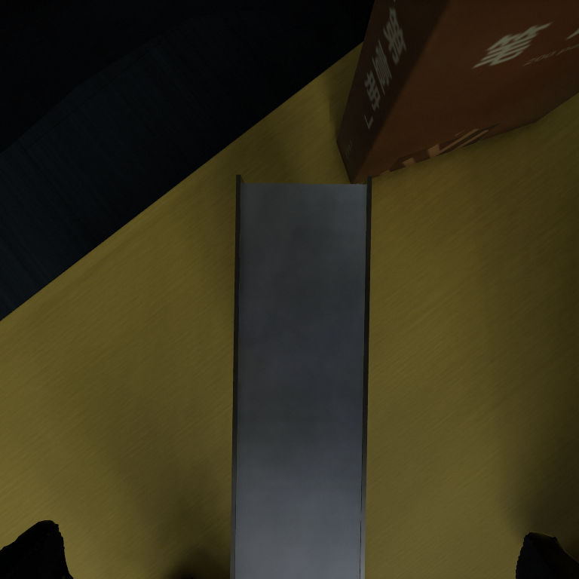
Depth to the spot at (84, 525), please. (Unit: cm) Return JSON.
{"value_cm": 39.0}

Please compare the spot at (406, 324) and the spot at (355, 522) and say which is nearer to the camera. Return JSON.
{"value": "spot at (355, 522)"}

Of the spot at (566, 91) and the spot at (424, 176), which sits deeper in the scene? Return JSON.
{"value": "spot at (424, 176)"}

